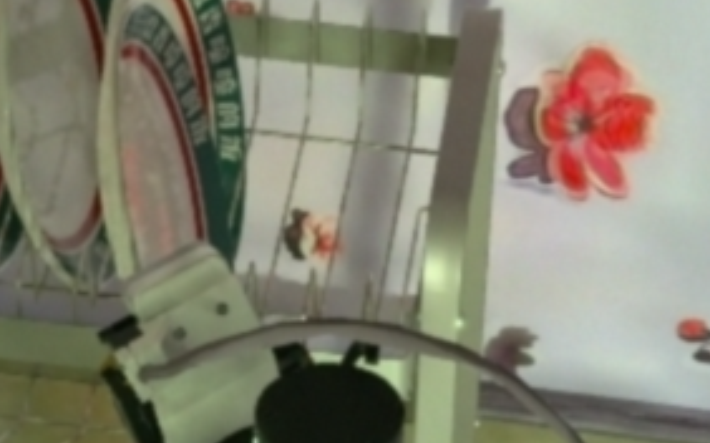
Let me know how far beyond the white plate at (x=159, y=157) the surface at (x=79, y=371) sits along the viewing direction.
1.8 ft
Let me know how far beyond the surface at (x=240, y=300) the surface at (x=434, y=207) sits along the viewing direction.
1.1 ft
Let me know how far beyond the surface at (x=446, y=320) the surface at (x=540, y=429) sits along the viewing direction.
1.4 ft
